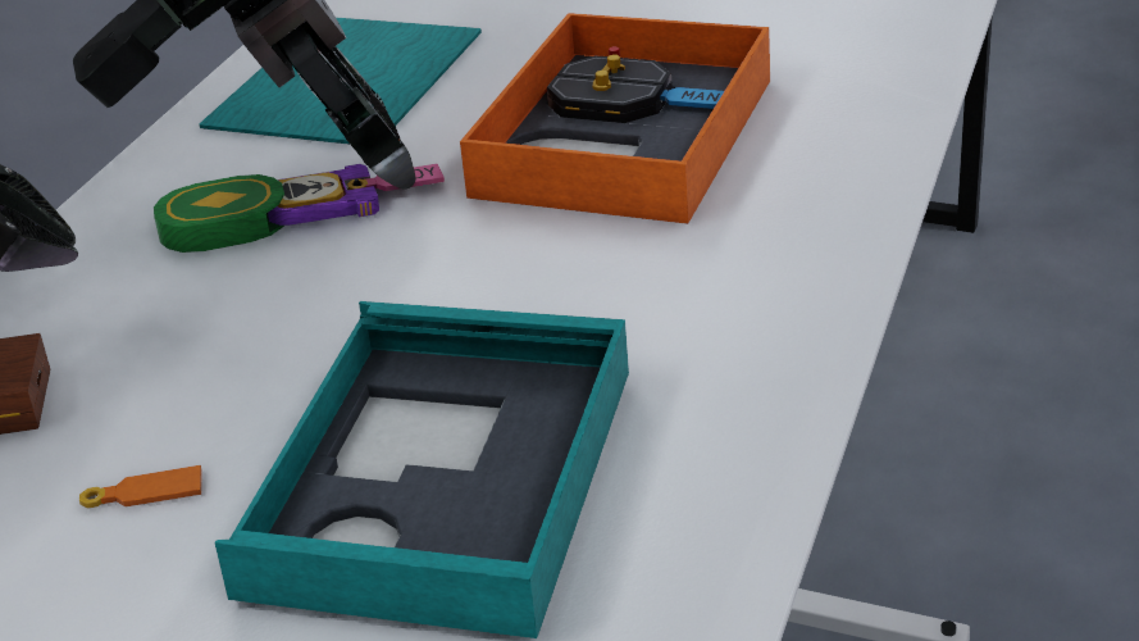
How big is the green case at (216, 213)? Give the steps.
Actual size ≈ 8.6 cm
Opposite edges: (156, 225), (280, 202)
Size in pixels = √((280 − 156)² + (225 − 202)²) = 126 px
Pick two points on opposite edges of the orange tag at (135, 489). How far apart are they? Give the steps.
Actual size ≈ 6.7 cm
Opposite edges: (79, 499), (202, 479)
Size in pixels = √((202 − 79)² + (499 − 479)²) = 125 px
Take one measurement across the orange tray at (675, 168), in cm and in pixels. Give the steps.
Actual size ≈ 17.7 cm
Opposite edges: (495, 98), (743, 127)
Size in pixels = √((743 − 495)² + (127 − 98)²) = 250 px
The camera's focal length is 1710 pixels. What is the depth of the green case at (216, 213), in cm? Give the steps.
Depth = focal length × actual size / size in pixels = 1710 × 8.6 / 126 = 116.7 cm
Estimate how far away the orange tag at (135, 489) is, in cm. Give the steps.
Depth = focal length × actual size / size in pixels = 1710 × 6.7 / 125 = 91.7 cm
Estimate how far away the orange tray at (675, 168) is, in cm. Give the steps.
Depth = focal length × actual size / size in pixels = 1710 × 17.7 / 250 = 121.1 cm
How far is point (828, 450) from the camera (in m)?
0.92
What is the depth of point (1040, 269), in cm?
245.2
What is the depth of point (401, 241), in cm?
115.2
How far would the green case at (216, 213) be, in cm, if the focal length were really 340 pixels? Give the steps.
Depth = focal length × actual size / size in pixels = 340 × 8.6 / 126 = 23.2 cm
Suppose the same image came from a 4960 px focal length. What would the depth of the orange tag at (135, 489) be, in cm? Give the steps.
Depth = focal length × actual size / size in pixels = 4960 × 6.7 / 125 = 265.9 cm
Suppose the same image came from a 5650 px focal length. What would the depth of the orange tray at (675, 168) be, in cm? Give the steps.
Depth = focal length × actual size / size in pixels = 5650 × 17.7 / 250 = 400.0 cm
